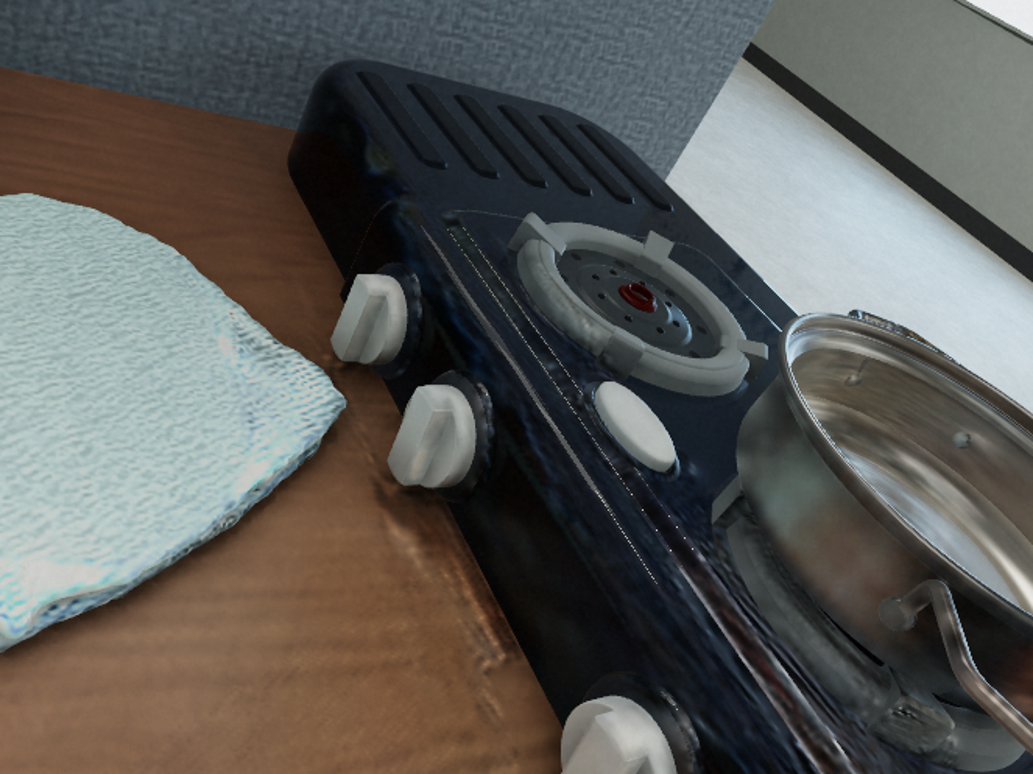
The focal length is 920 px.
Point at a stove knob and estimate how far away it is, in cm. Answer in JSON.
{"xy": [360, 321], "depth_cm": 27.1}
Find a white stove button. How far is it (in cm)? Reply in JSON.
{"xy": [644, 444], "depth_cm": 22.6}
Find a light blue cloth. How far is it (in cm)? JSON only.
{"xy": [11, 466], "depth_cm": 19.8}
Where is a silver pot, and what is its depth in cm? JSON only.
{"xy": [973, 567], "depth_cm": 22.8}
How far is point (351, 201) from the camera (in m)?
0.321
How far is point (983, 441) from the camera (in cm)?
24.1
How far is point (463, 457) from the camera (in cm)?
23.8
